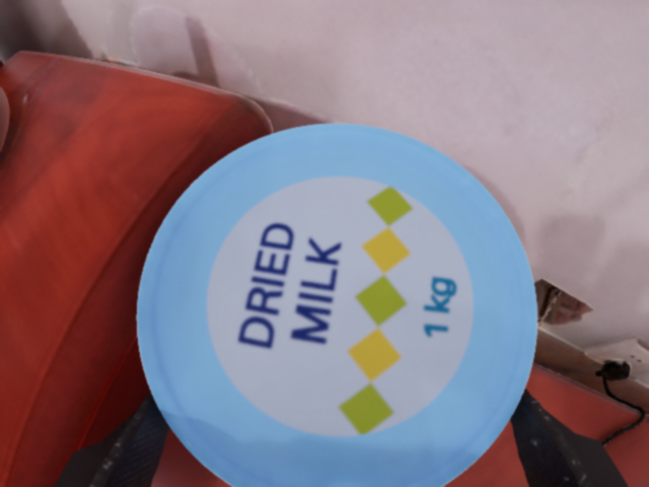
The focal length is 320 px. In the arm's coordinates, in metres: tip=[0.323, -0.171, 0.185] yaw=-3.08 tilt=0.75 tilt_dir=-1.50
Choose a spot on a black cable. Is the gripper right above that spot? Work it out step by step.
Black cable: pixel (621, 432)
Spot straight below the gripper: (331, 373)
Gap right in the image: about 0.284 m
Gap up in the image: about -0.100 m
Image right, in the arm's axes = (cos(yaw), sin(yaw)) = (cos(-3.08), sin(-3.08)) = (-0.998, -0.062)
Image up, in the arm's axes = (-sin(yaw), cos(yaw)) = (0.062, -0.998)
Move = gap right * image right + gap up * image up = 0.284 * (-0.998, -0.062) + (-0.100) * (0.062, -0.998) = (-0.290, 0.082) m
Target = tip + move = (0.323, -0.171) + (-0.290, 0.082) = (0.033, -0.089) m
Length of the move = sqrt((-0.290)^2 + 0.082^2) = 0.301 m
Lined up (within 0.02 m)? 0.301 >= 0.02, so no
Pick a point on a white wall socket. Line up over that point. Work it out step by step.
White wall socket: pixel (614, 359)
Spot straight below the gripper: (331, 373)
Gap right in the image: about 0.338 m
Gap up in the image: about -0.027 m (measured parallel to the ground, though from here the point appears above the landing spot)
Image right, in the arm's axes = (cos(yaw), sin(yaw)) = (cos(-3.08), sin(-3.08)) = (-0.998, -0.062)
Image up, in the arm's axes = (-sin(yaw), cos(yaw)) = (0.062, -0.998)
Move = gap right * image right + gap up * image up = 0.338 * (-0.998, -0.062) + (-0.027) * (0.062, -0.998) = (-0.339, 0.006) m
Target = tip + move = (0.323, -0.171) + (-0.339, 0.006) = (-0.016, -0.165) m
Length of the move = sqrt((-0.339)^2 + 0.006^2) = 0.339 m
Lined up before the move (within 0.02 m)? 0.339 >= 0.02, so no
